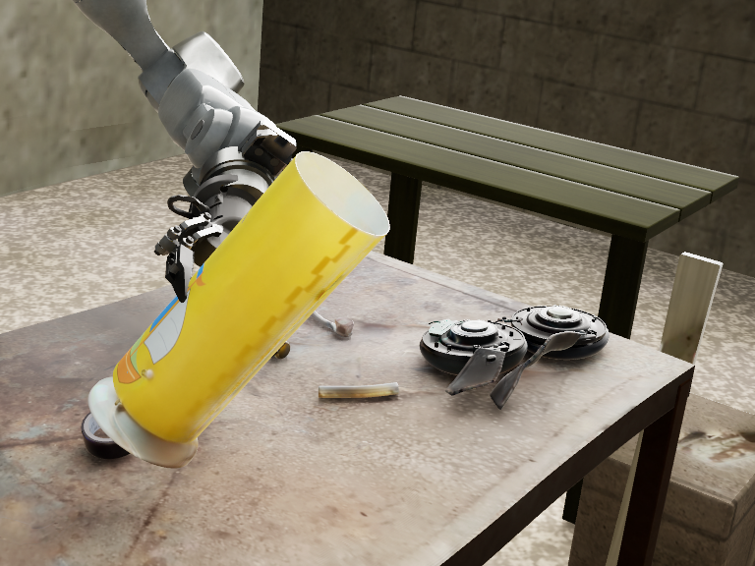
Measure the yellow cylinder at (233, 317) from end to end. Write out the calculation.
Physical size ≈ 28.1 cm
Opposite edges: (121, 446), (356, 178)
Size in the image = sqrt((356 - 121)^2 + (446 - 178)^2) = 356 px
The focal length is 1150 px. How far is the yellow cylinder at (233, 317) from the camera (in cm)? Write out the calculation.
Distance = focal length * physical size / size in the image = 1150 * 28.1 / 356 = 90.8 cm
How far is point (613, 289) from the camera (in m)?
2.295
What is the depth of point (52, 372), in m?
1.157
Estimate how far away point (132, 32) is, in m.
1.416
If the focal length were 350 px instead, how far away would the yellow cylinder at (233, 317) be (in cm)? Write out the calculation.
Distance = focal length * physical size / size in the image = 350 * 28.1 / 356 = 27.6 cm
